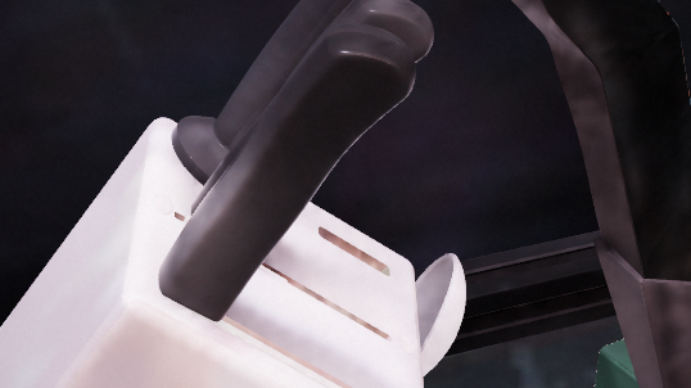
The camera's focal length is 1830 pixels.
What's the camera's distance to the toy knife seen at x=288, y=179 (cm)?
about 30.2 cm

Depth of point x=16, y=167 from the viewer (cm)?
about 47.5 cm

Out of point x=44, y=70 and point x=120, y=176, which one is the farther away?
point x=44, y=70

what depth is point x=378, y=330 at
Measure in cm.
about 35.5 cm

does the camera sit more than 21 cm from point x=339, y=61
yes

